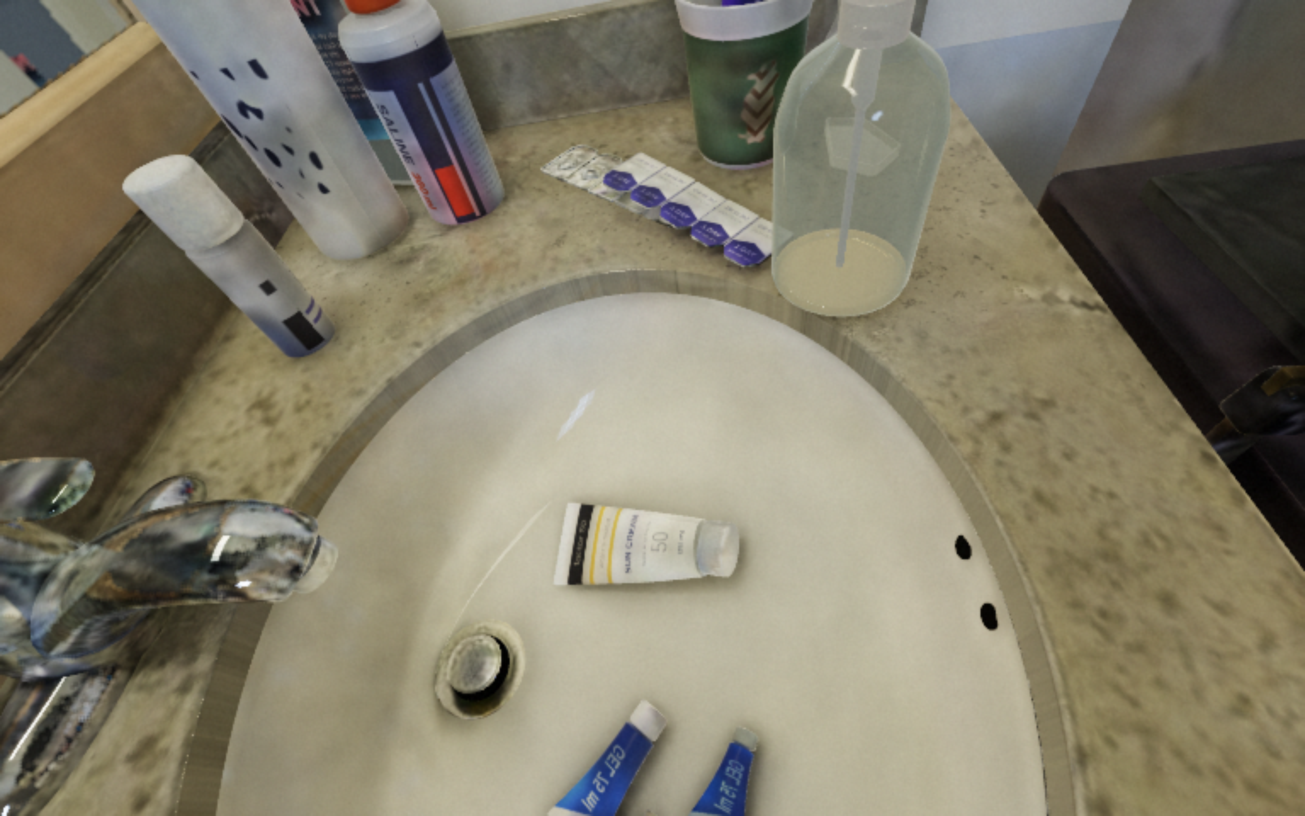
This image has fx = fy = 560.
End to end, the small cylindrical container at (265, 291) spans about 8.2 centimetres.
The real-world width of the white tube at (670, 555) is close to 5.0 centimetres.
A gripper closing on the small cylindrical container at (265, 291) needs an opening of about 3.6 centimetres.
